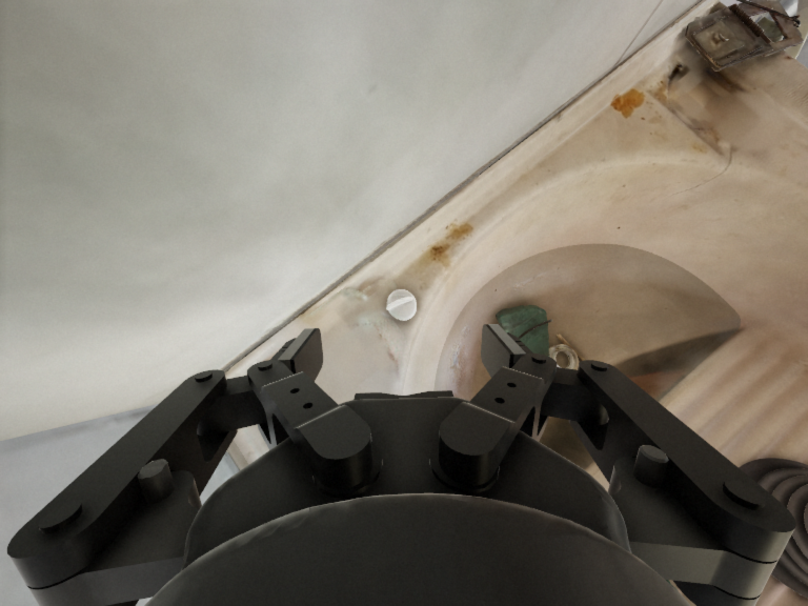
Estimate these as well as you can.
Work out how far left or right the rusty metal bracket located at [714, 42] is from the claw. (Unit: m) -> About 0.282m to the right.
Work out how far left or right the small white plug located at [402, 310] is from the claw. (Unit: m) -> About 0.001m to the right.
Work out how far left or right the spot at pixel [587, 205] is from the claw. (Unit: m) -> About 0.207m to the right.
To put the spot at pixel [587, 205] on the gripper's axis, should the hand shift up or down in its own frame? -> In gripper coordinates, pointing straight at the spot at pixel [587, 205] requires the gripper to move up.
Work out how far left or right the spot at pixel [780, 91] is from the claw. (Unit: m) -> About 0.351m to the right.
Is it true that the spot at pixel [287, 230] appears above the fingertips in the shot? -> Yes.
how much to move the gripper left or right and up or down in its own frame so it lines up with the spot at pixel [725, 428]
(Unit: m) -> Move the gripper 0.349m to the right and 0.152m down.
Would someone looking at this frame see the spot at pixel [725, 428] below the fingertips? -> Yes.
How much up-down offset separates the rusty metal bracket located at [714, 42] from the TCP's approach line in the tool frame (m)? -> 0.216m up in the wrist view.
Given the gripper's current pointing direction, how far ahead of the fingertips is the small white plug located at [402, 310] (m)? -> The small white plug located at [402, 310]: 0.071m.
